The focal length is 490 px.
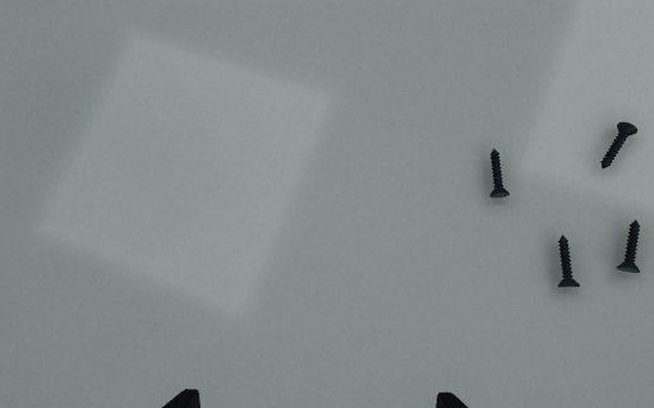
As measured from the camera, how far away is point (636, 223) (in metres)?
0.175

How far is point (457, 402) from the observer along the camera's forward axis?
9.6 cm

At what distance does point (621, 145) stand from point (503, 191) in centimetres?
4.6

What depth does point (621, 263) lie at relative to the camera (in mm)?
174

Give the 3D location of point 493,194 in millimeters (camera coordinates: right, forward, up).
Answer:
(62, 183, 4)

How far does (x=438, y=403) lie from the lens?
0.333 feet

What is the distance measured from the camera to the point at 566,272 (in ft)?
0.573

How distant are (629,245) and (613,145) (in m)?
0.037

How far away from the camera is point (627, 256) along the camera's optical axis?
6.83 inches

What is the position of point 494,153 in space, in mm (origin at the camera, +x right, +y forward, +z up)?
(64, 187, 19)

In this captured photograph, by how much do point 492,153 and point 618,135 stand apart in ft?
0.150

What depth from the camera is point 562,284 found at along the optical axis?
0.569ft

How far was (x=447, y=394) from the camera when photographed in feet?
0.327
